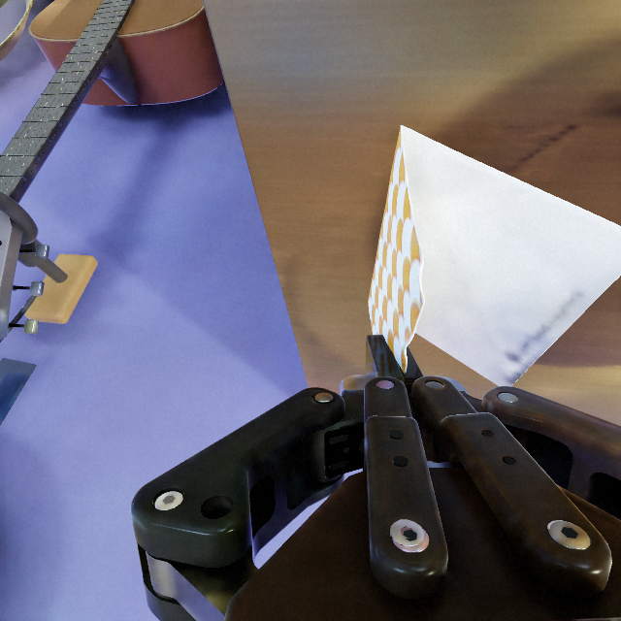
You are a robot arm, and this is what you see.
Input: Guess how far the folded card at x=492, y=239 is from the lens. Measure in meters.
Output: 0.132 m.
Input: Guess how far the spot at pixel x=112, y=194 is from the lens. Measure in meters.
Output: 0.708 m.
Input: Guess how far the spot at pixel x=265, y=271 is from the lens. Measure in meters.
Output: 0.592 m.
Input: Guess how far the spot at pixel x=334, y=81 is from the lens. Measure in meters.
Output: 0.161 m.
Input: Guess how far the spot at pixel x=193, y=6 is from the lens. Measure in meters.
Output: 0.646 m.
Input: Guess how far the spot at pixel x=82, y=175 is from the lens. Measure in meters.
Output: 0.743 m.
